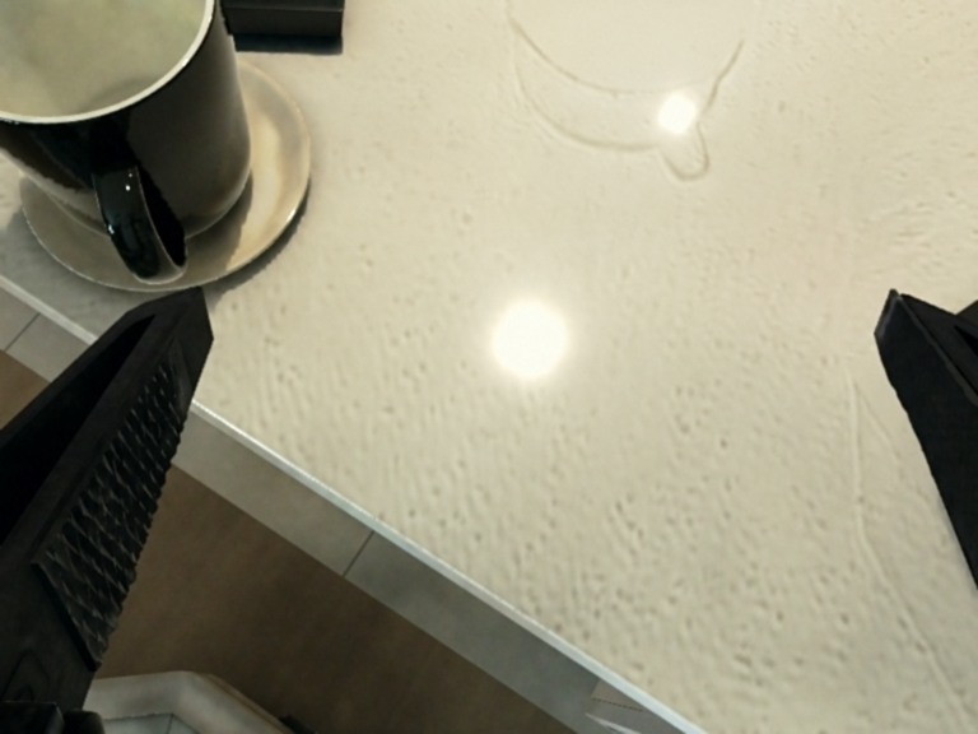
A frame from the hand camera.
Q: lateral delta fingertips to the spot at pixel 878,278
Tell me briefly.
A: Something like 15.3 centimeters to the right.
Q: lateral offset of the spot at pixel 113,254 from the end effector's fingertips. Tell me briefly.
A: 15.7 centimeters to the left or so.
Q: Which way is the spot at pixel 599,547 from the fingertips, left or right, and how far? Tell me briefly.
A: 3.2 centimeters to the right, roughly.
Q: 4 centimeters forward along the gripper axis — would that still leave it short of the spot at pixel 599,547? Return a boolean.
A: true
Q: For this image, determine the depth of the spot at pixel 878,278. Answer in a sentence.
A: I'd estimate 34.0 centimeters.
